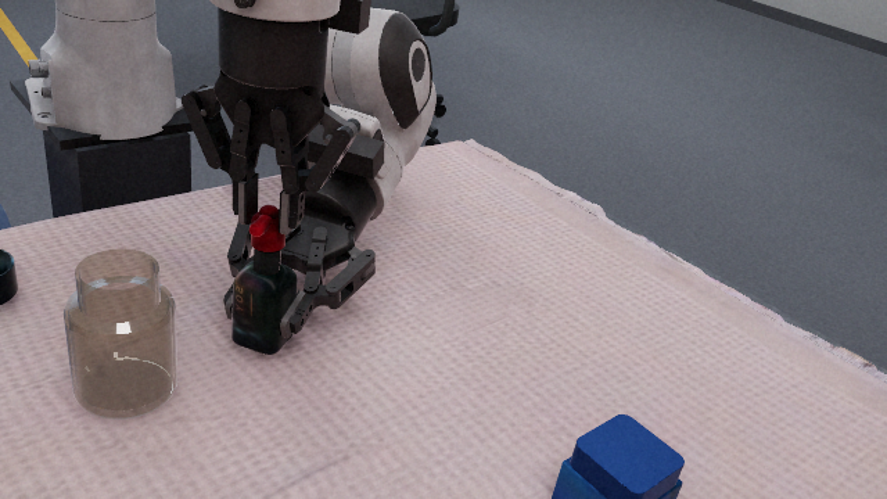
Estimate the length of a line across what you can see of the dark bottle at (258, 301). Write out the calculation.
Real size ≈ 4.7 cm
Opposite edges: (232, 300), (290, 303)
Size in pixels = √((290 − 232)² + (303 − 300)²) = 58 px
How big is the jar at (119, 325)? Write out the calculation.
Real size ≈ 12.4 cm
Opposite edges: (117, 249), (123, 418)
Size in pixels = √((123 − 117)² + (418 − 249)²) = 169 px
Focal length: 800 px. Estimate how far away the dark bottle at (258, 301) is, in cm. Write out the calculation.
Distance from the camera = focal length × real size ÷ size in pixels = 800 × 4.7 ÷ 58 = 64.8 cm
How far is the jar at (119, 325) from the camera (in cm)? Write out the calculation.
Distance from the camera = focal length × real size ÷ size in pixels = 800 × 12.4 ÷ 169 = 58.7 cm
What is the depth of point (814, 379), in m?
0.764
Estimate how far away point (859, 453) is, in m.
0.680
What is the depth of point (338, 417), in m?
0.626
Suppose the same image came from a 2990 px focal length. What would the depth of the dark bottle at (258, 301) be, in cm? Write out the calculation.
Distance from the camera = focal length × real size ÷ size in pixels = 2990 × 4.7 ÷ 58 = 242.3 cm
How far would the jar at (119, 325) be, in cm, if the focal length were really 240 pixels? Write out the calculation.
Distance from the camera = focal length × real size ÷ size in pixels = 240 × 12.4 ÷ 169 = 17.6 cm
